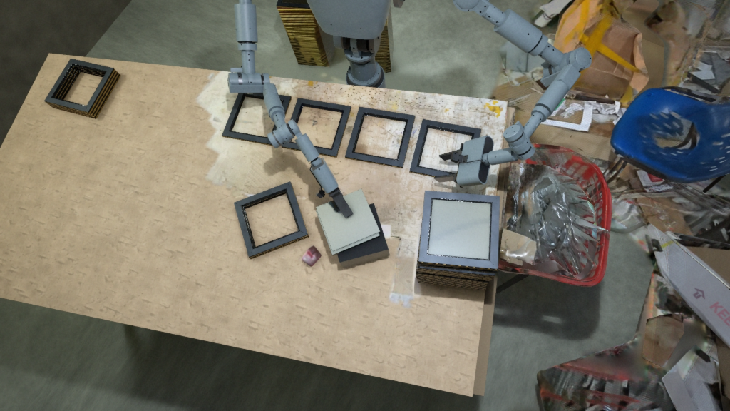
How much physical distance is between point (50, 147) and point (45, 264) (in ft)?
1.565

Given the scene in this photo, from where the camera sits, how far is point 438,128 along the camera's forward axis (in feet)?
5.476

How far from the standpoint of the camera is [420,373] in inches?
54.90

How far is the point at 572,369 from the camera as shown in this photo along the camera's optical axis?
2030mm

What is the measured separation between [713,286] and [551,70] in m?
1.357

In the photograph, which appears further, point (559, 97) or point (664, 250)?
point (664, 250)

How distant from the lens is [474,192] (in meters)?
1.578

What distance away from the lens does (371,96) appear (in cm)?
175.6

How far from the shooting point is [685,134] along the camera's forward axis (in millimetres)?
2191

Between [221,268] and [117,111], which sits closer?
[221,268]

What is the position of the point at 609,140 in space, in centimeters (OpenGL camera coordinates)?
(136.0, 36.3, -262.9)

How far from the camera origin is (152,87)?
1.882 meters

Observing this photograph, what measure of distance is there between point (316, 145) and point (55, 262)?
1.000 m

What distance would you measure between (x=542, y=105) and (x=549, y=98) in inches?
1.07

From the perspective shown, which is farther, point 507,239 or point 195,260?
point 507,239

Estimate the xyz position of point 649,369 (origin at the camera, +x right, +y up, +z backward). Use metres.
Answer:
(1.195, -0.690, -1.981)

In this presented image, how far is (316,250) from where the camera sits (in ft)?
5.055
